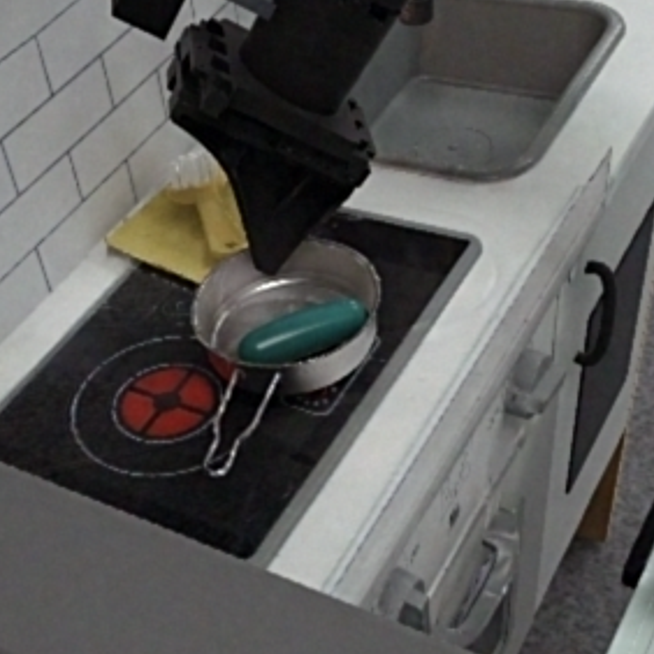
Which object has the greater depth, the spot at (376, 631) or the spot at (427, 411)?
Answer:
the spot at (427, 411)
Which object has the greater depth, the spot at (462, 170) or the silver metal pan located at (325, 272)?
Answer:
the spot at (462, 170)
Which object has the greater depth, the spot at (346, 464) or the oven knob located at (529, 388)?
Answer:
the oven knob located at (529, 388)
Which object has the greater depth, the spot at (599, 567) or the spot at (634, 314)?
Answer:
the spot at (599, 567)
